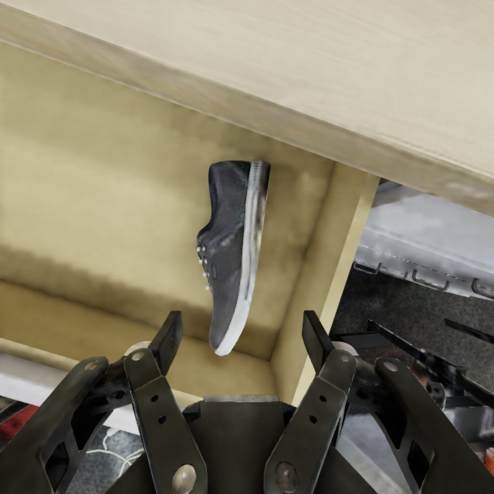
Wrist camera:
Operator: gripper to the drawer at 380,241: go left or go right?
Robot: right
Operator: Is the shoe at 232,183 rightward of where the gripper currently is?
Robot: no
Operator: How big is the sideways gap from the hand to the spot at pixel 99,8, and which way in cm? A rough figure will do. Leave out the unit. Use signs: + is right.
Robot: -8
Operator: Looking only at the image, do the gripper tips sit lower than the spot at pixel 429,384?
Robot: no
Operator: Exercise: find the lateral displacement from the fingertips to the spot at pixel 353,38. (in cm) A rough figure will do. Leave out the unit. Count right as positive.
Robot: +7
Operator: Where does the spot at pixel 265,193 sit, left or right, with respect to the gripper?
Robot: right
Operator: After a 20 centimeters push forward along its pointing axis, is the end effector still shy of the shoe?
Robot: no
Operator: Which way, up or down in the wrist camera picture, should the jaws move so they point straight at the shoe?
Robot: up
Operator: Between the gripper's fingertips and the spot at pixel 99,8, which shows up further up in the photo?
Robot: the spot at pixel 99,8
